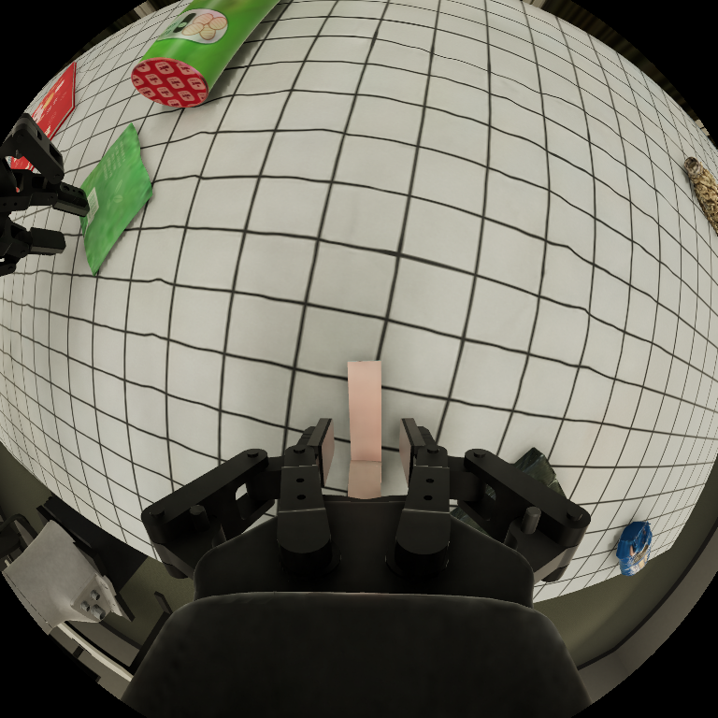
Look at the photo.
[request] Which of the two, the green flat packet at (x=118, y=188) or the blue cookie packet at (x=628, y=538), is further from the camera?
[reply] The blue cookie packet.
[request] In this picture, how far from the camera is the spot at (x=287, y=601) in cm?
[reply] 2.3cm.
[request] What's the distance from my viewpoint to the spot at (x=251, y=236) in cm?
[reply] 15.2cm.
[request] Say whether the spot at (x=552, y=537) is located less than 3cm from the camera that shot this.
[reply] No.
